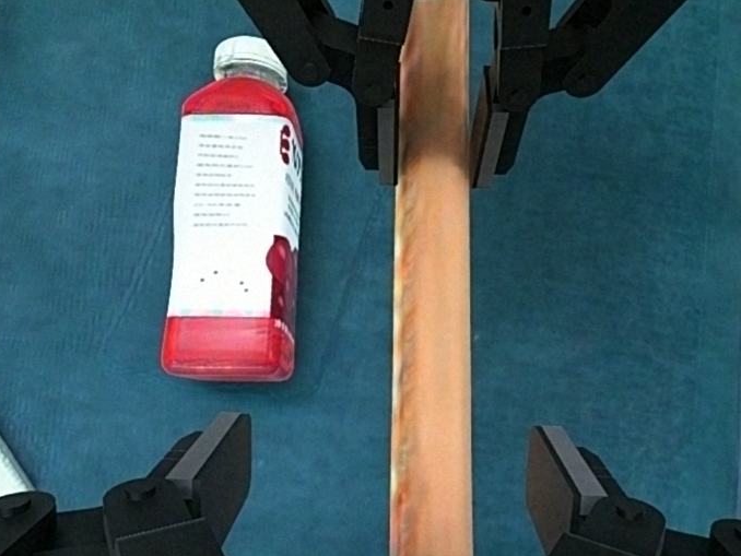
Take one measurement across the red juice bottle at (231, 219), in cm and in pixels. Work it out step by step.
Physical span ≈ 6.6 cm
Edges: (173, 217), (299, 222)
Apparent span = sqrt((299 - 173)^2 + (222 - 217)^2) = 126 px
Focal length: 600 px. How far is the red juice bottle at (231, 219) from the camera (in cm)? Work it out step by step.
Depth = focal length * physical span / apparent span = 600 * 6.6 / 126 = 31.4 cm
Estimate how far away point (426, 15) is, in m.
0.215
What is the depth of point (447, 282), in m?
0.196
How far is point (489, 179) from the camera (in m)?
0.209
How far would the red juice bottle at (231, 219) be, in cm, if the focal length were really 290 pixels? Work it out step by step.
Depth = focal length * physical span / apparent span = 290 * 6.6 / 126 = 15.2 cm
